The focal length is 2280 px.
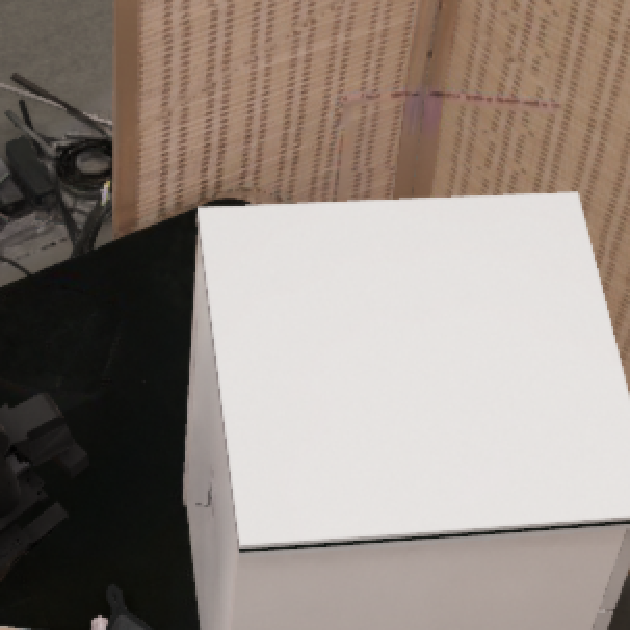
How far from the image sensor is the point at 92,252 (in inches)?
117.66

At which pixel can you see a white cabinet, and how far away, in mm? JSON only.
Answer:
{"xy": [475, 593], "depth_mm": 2223}

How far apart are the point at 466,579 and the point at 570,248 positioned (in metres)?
0.366

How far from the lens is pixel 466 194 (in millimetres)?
3284

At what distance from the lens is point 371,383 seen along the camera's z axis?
7.221ft

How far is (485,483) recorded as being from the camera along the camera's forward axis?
7.024 feet

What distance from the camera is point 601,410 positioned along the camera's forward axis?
2203 millimetres

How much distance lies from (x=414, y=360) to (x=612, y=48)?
83.4 cm

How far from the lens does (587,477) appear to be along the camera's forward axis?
2154 mm

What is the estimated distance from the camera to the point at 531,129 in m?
3.104

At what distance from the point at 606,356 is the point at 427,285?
0.192 metres

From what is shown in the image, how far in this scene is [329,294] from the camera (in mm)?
2263

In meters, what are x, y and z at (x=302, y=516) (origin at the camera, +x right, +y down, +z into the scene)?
(-0.011, 0.186, 2.103)

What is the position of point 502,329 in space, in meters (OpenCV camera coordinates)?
(0.185, 0.014, 2.253)
